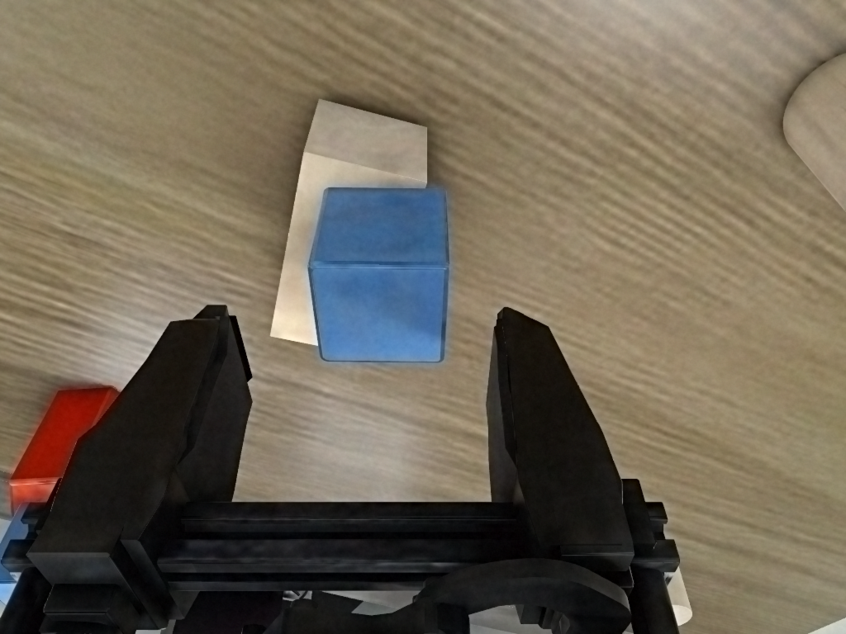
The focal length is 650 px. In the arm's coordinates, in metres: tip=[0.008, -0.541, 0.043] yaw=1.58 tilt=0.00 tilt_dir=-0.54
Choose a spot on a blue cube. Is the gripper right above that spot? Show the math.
Blue cube: pixel (374, 266)
Spot straight below the gripper: (370, 315)
Gap right in the picture ≈ 0.001 m
Gap up in the picture ≈ 0.013 m
Picture right, in the arm's axes = (cos(yaw), sin(yaw)) = (cos(1.58), sin(1.58)) = (-0.009, 1.000)
Picture up, in the arm's axes = (-sin(yaw), cos(yaw)) = (-1.000, -0.009)
Move = gap right × picture right + gap up × picture up = 0.001 × (-0.009, 1.000) + 0.013 × (-1.000, -0.009) = (-0.013, 0.001) m
Target = tip + move = (0.008, -0.541) + (-0.013, 0.001) = (-0.005, -0.540) m
Distance to move = √((-0.013)² + 0.001²) = 0.013 m
Lined up (within 0.02 m)? 0.013 < 0.02, so yes
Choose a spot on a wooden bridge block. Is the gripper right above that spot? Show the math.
Wooden bridge block: pixel (370, 136)
Spot straight below the gripper: (370, 315)
Gap right in the picture ≈ -0.002 m
Gap up in the picture ≈ 0.019 m
Picture right, in the arm's axes = (cos(yaw), sin(yaw)) = (cos(1.58), sin(1.58)) = (-0.009, 1.000)
Picture up, in the arm's axes = (-sin(yaw), cos(yaw)) = (-1.000, -0.009)
Move = gap right × picture right + gap up × picture up = -0.002 × (-0.009, 1.000) + 0.019 × (-1.000, -0.009) = (-0.019, -0.002) m
Target = tip + move = (0.008, -0.541) + (-0.019, -0.002) = (-0.011, -0.543) m
Distance to move = √((-0.019)² + (-0.002)²) = 0.019 m
Lined up (within 0.02 m)? 0.019 < 0.02, so yes
